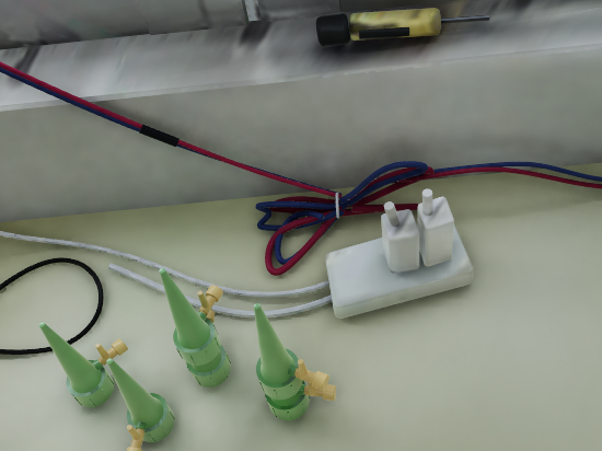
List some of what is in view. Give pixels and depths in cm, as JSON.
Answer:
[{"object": "twin wire", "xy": [172, 141], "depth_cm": 60.1}, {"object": "white electrical block", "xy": [349, 280], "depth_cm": 60.0}, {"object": "charger", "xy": [395, 235], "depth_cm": 56.1}]

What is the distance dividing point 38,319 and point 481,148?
0.394m

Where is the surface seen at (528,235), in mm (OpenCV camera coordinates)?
(187, 9, 627)

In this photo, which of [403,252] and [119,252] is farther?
[119,252]

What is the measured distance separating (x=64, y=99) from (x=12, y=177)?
0.126m

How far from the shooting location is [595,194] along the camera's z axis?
2.110 feet

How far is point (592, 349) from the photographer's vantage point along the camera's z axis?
1.845 ft

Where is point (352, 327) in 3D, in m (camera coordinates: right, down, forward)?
(0.041, 0.080, 0.598)

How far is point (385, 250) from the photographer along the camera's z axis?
59.1 cm

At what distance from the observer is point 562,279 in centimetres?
60.0

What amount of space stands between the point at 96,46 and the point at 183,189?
14.0cm

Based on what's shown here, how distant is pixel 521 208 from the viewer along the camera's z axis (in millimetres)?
644

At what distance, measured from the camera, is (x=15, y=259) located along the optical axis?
679 mm

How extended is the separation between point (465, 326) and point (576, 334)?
8.2cm

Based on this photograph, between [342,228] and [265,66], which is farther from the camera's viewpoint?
[342,228]

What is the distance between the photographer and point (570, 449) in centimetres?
52.2

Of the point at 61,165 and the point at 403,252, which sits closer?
the point at 403,252

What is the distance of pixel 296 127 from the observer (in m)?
0.620
